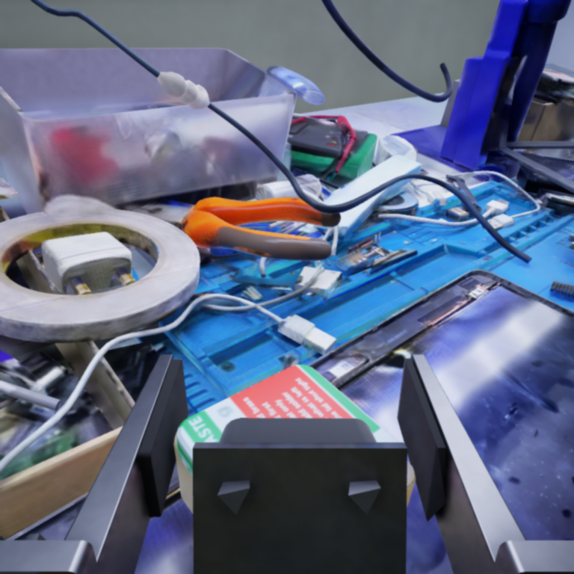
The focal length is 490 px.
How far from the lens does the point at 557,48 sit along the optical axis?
3.230 ft

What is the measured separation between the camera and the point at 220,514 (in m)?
0.063

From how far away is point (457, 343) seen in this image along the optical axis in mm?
276

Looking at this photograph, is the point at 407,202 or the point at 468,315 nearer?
the point at 468,315

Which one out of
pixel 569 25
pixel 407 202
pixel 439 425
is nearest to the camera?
pixel 439 425

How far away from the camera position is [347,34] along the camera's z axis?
40.6 centimetres

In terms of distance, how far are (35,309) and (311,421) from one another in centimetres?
18.6

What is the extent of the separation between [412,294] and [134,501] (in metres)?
0.237

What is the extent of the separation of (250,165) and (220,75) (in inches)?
6.92

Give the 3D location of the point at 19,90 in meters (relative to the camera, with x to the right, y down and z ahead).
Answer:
(-0.216, -0.159, 0.400)

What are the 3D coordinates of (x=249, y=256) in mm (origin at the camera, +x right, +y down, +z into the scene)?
(-26, -21, 338)

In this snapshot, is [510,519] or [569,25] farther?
[569,25]

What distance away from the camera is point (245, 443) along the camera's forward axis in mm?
64

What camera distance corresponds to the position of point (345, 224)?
347 millimetres

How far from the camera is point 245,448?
0.062 m

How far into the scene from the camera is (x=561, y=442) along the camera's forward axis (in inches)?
8.78

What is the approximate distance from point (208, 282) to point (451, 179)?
1.000ft
